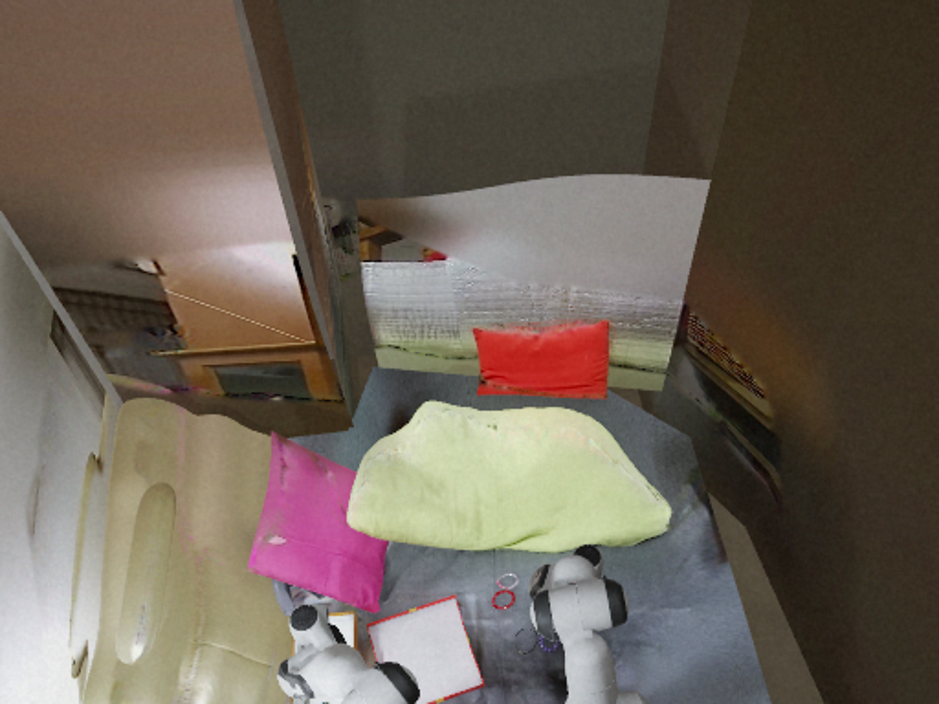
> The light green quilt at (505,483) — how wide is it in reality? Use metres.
Roughly 0.4 m
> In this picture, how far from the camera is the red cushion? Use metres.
Roughly 3.1 m
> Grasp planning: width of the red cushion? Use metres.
Roughly 0.2 m
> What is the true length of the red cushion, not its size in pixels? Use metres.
Roughly 0.4 m
